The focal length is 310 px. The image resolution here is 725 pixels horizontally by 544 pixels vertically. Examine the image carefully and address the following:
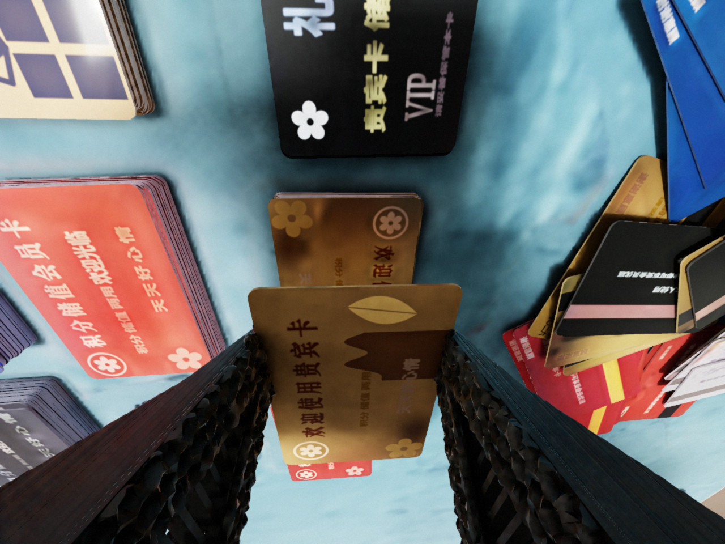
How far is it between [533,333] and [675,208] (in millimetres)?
74

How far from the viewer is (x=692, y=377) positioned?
17.7 cm

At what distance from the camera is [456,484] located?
80mm

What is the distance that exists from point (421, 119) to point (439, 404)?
85 mm

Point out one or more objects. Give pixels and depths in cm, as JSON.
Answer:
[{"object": "gold card", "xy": [378, 337], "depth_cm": 8.7}]

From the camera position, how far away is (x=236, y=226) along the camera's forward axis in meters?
0.119

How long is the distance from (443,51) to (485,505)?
11.5 centimetres

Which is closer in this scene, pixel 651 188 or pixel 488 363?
pixel 488 363

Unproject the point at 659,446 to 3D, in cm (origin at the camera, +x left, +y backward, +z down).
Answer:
(-23.7, -24.9, 13.9)

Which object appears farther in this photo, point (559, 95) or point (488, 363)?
point (559, 95)

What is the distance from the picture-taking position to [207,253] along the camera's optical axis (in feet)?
0.410

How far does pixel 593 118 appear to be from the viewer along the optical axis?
10.7 cm

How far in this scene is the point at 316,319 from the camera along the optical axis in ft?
0.267

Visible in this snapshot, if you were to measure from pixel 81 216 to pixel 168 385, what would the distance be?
0.105 m

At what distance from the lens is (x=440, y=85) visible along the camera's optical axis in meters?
0.089

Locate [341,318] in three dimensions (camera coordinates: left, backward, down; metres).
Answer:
(0.006, -0.082, 0.012)

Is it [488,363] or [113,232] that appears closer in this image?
[488,363]

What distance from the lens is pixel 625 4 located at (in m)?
0.090
